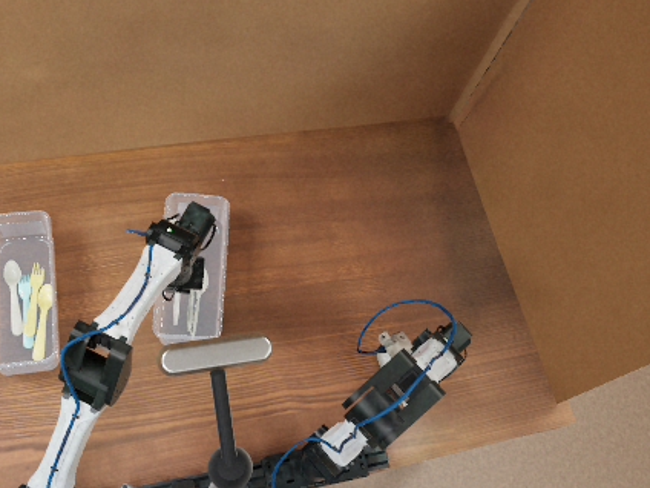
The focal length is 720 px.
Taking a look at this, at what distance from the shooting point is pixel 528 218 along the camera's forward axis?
1.554 m

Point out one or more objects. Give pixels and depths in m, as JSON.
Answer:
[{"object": "clear plastic container", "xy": [8, 244], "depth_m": 1.473}]

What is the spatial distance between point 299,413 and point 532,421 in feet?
1.647

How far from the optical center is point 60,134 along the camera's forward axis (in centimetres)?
150.3

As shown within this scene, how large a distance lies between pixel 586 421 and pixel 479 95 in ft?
4.078

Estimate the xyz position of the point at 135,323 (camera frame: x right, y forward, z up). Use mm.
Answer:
(-289, 1078, -121)

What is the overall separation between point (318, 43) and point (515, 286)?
69.9 cm

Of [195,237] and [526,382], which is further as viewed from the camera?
[526,382]

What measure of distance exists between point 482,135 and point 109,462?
1.084 metres

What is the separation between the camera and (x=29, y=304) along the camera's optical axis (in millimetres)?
1415

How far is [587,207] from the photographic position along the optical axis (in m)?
1.356

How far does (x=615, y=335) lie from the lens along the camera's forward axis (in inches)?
52.60

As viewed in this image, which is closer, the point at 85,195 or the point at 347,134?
the point at 85,195

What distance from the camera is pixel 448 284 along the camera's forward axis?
163.0 cm

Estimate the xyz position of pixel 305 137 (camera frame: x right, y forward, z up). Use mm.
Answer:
(-47, 1722, 255)

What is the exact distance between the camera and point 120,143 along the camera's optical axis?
1591 millimetres

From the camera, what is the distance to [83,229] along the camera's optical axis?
152.1 centimetres

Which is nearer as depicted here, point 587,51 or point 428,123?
point 587,51
